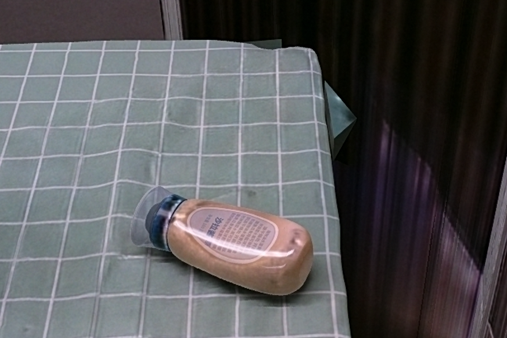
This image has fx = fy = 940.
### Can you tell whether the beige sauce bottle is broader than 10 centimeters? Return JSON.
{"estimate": false}

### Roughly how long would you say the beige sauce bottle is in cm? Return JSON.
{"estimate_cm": 15.7}

